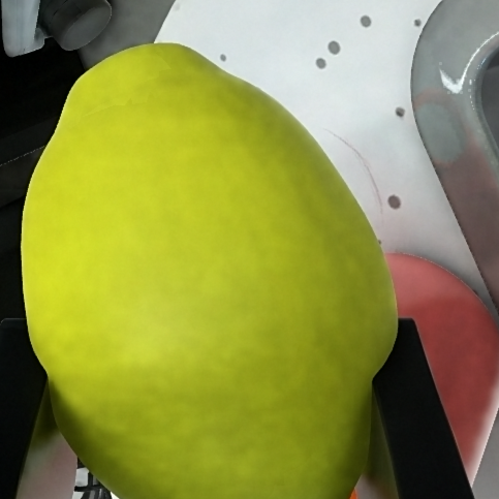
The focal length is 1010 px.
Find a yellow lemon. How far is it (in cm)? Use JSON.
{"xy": [185, 282], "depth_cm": 9.3}
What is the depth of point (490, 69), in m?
0.201
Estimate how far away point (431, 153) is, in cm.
21.1
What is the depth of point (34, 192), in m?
0.105
